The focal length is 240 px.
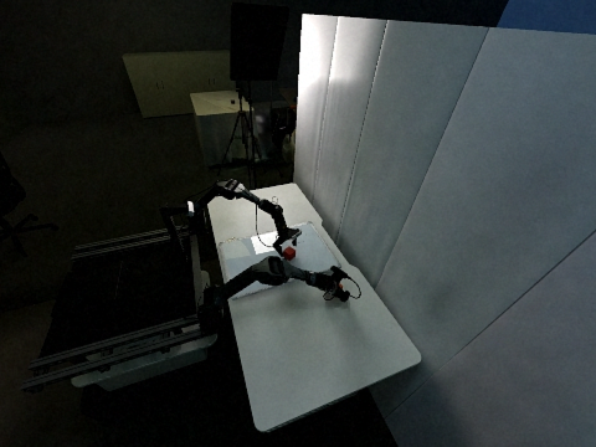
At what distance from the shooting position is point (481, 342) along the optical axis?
2.636ft

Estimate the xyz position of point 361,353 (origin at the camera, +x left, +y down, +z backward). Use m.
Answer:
(-0.253, 0.530, -1.025)

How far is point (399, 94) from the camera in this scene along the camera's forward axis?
0.898 m

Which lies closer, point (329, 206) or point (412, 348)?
point (412, 348)

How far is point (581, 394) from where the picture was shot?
0.606m

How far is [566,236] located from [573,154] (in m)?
0.170

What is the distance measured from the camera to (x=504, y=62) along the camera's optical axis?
602mm

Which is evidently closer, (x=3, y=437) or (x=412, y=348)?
(x=412, y=348)

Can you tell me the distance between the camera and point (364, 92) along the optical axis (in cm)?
106.5

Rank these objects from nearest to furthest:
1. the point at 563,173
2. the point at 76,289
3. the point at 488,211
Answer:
the point at 563,173, the point at 488,211, the point at 76,289

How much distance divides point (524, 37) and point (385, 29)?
0.478 meters

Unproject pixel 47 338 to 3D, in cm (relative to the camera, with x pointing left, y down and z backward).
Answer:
(102.2, 46.8, -91.5)

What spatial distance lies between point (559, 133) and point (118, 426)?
86.51 inches

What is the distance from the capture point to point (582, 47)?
492 millimetres

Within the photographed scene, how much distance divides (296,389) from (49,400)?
1639 millimetres

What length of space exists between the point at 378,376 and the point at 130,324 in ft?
3.370

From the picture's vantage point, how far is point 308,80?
1.514 m

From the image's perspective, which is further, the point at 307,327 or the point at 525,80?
the point at 307,327

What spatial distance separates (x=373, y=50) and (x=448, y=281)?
894 millimetres

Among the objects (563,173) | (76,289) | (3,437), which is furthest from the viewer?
(3,437)

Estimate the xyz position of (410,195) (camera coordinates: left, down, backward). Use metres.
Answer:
(-0.408, -0.103, -0.945)

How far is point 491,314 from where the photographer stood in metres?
0.756

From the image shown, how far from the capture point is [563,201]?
1.842 ft
